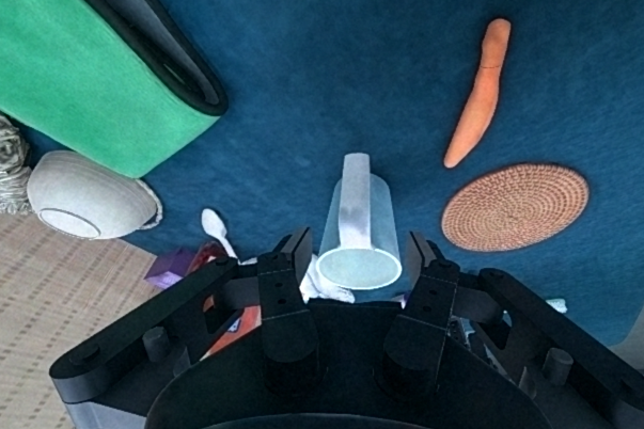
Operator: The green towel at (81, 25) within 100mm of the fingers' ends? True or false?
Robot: False.
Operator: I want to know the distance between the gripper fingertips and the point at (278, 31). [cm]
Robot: The point at (278, 31) is 16.6cm away.
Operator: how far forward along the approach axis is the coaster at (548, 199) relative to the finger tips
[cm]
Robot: Approx. 15.6cm.
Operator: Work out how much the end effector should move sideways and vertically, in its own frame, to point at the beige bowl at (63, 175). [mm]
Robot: Move 307mm left and 20mm up.
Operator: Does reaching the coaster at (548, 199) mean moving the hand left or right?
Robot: Right, as far as I can tell.
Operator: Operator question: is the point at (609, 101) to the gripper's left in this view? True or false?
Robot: False.
